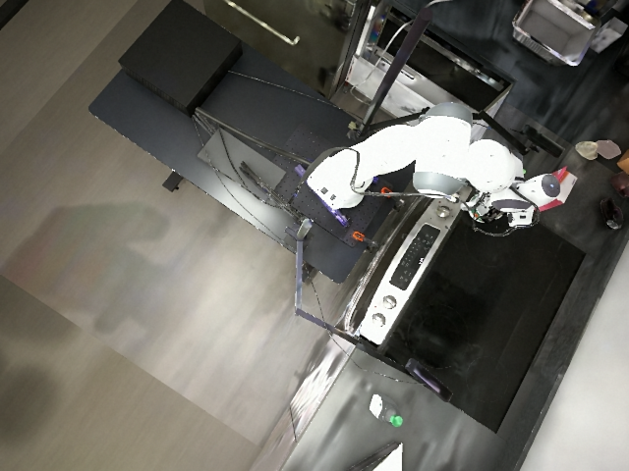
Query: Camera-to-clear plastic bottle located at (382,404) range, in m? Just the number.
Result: 1.35
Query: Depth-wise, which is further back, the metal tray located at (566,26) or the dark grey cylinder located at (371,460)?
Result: metal tray
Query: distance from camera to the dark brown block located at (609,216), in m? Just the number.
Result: 1.64
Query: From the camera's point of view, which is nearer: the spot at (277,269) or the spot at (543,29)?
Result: spot at (543,29)
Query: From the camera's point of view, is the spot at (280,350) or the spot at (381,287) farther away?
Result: spot at (280,350)
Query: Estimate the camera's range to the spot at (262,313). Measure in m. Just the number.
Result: 2.39
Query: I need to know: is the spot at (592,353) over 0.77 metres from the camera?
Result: Yep
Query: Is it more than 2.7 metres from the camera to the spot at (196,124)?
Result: Nope
